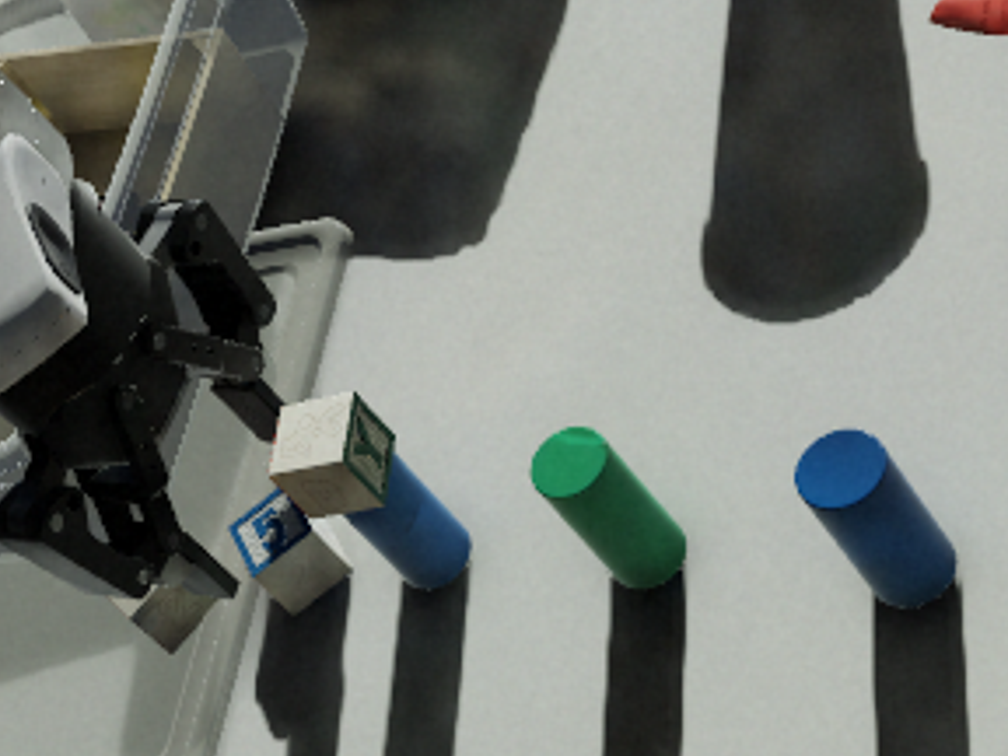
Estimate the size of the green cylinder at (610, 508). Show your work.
True size: about 6.7 cm
Edge pixels: (546, 437), (671, 576)
Apparent size = sqrt((671 - 546)^2 + (576 - 437)^2) = 187 px
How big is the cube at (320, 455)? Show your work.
True size: about 4.2 cm
Edge pixels: (273, 455), (392, 455)
Apparent size = 392 - 273 = 119 px
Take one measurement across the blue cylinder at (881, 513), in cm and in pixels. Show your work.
True size: about 2.8 cm
Edge pixels: (839, 545), (913, 490)
Apparent size = sqrt((913 - 839)^2 + (545 - 490)^2) = 92 px
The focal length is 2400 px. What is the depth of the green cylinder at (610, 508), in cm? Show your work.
Depth = focal length * true size / apparent size = 2400 * 6.7 / 187 = 86.0 cm
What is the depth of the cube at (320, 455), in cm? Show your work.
Depth = focal length * true size / apparent size = 2400 * 4.2 / 119 = 84.7 cm
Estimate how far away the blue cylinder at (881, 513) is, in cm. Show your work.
Depth = focal length * true size / apparent size = 2400 * 2.8 / 92 = 73.0 cm
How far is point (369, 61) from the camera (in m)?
1.09
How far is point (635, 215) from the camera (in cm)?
93.9
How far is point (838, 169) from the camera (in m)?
0.89
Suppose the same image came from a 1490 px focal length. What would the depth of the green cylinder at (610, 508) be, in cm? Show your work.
Depth = focal length * true size / apparent size = 1490 * 6.7 / 187 = 53.4 cm
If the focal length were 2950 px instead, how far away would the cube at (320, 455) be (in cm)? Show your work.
Depth = focal length * true size / apparent size = 2950 * 4.2 / 119 = 104.1 cm
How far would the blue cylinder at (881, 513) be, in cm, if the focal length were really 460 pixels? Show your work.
Depth = focal length * true size / apparent size = 460 * 2.8 / 92 = 14.0 cm
